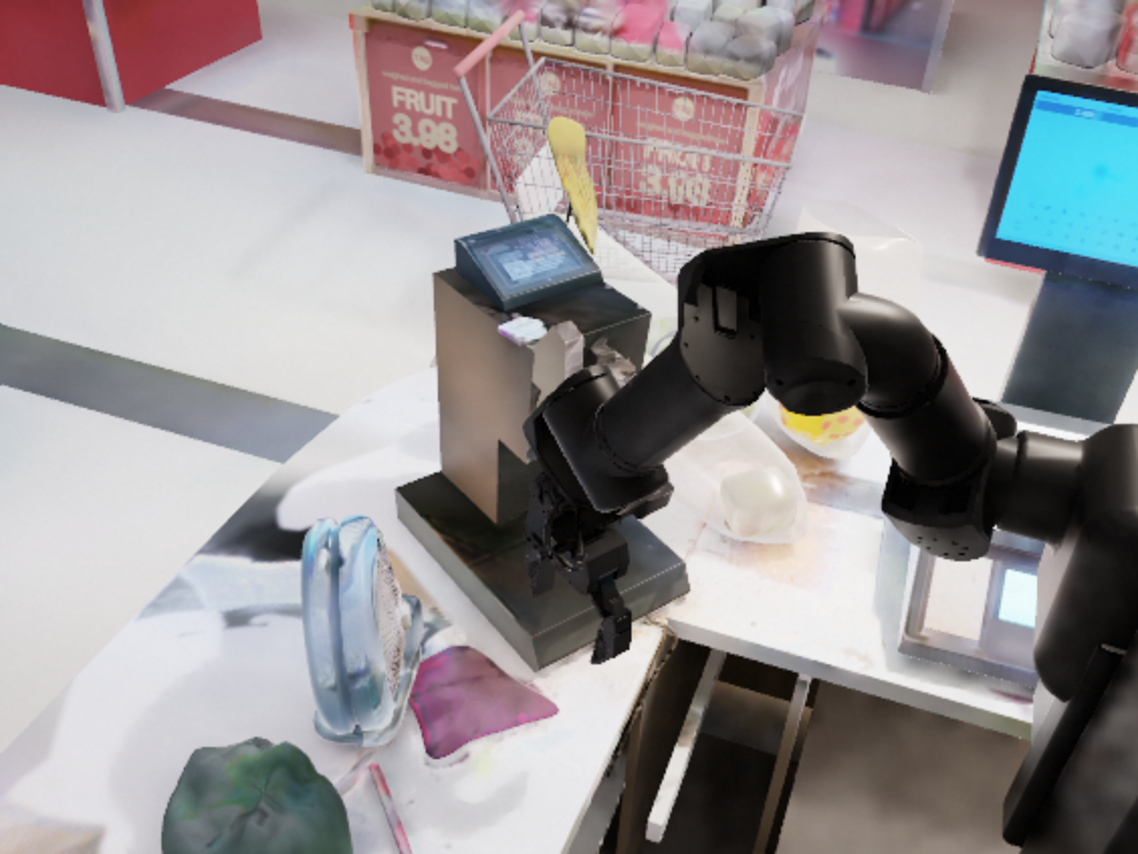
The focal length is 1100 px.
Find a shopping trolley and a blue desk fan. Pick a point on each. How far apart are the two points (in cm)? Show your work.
Shopping trolley: pixel (529, 198), depth ≈ 276.1 cm
Blue desk fan: pixel (360, 592), depth ≈ 115.1 cm
Gap across the image ≈ 83.3 cm
Depth gap = 276.1 − 115.1 = 161.0 cm
Distance = √(gap across the image² + depth gap²) = √(83.3² + 161.0²) = 181.3 cm
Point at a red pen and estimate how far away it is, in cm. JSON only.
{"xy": [406, 852], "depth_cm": 115.6}
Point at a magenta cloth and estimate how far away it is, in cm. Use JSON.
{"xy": [440, 701], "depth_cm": 132.1}
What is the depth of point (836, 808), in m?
1.618
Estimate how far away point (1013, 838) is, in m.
1.108
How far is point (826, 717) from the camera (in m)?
1.749
